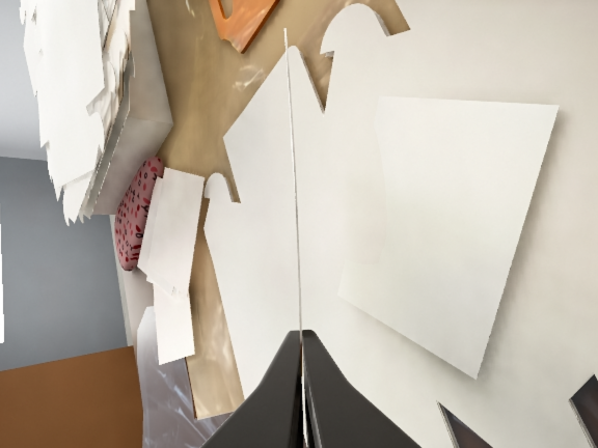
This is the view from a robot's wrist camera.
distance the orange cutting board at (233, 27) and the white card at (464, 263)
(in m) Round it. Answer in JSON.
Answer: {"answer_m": 0.28}
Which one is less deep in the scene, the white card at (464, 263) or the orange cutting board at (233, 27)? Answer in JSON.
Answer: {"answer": "white card"}
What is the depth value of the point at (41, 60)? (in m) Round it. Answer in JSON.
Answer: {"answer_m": 0.56}
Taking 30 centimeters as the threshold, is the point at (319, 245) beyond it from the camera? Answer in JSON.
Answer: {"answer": false}
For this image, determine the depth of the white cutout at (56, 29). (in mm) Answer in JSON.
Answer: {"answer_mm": 469}
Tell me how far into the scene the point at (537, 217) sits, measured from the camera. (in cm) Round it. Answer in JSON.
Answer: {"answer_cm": 16}
